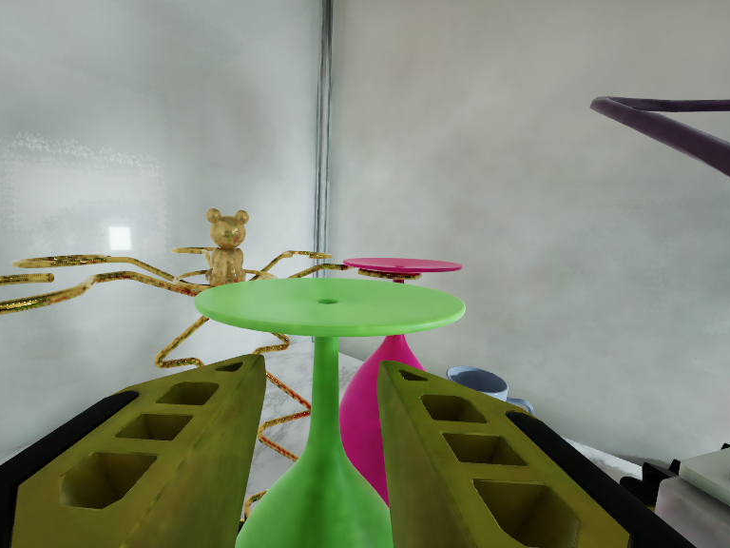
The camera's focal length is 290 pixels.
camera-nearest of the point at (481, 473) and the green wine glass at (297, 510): the point at (481, 473)
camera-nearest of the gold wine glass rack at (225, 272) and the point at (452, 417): the point at (452, 417)
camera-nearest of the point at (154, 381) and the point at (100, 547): the point at (100, 547)
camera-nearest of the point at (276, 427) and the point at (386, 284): the point at (386, 284)
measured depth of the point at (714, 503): 116 millimetres
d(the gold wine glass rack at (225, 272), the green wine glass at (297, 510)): 131 millimetres
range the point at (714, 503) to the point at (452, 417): 107 millimetres
